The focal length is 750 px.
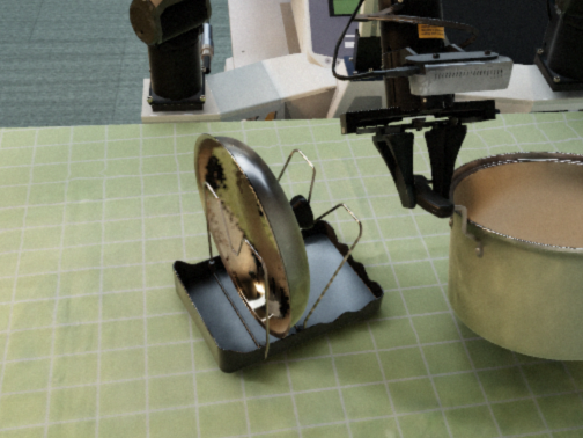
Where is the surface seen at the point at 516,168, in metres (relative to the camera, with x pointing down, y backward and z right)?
(-0.055, -0.819, 0.248)

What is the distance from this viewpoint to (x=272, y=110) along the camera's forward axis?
1.22 metres

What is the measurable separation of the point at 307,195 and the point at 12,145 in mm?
411

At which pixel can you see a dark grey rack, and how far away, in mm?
(334, 294), 832 mm

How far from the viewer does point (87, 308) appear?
813 mm

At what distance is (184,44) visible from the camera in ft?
3.27

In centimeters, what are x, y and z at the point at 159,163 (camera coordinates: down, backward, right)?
(-7.3, -99.7, -17.7)

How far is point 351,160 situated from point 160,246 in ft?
0.95

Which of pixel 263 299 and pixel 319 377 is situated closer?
pixel 319 377

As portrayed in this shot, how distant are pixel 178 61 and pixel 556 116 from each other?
555mm

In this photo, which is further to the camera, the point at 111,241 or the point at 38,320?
the point at 111,241

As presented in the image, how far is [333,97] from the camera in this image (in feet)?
3.98

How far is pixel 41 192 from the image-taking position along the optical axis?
0.95 metres

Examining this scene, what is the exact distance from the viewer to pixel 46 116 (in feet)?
7.66

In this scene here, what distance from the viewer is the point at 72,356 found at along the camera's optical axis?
0.77 meters

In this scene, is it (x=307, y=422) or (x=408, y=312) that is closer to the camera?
(x=307, y=422)

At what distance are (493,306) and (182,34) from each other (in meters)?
0.56

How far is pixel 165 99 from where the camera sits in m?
1.05
